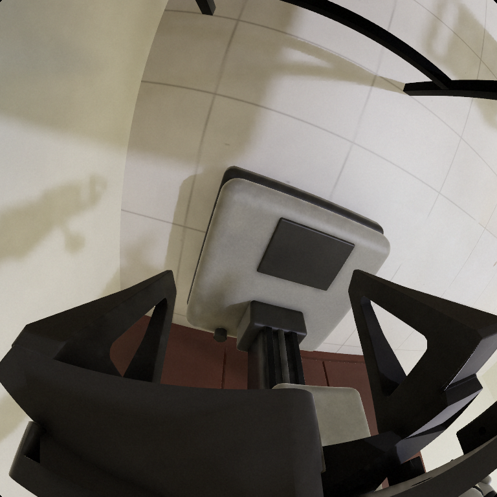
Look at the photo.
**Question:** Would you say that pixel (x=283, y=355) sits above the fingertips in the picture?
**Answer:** no

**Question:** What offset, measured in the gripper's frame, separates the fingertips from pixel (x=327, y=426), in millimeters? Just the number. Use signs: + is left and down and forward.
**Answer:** -104, 275, 13

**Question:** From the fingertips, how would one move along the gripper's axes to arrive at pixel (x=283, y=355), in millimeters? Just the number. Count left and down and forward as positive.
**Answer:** -71, 381, 226

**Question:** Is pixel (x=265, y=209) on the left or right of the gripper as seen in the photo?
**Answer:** right

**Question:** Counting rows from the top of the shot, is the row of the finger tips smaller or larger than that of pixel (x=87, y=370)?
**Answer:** smaller

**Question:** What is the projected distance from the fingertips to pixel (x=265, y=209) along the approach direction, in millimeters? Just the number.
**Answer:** 385

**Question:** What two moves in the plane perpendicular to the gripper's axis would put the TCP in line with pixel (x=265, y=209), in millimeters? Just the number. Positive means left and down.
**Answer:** -29, 103

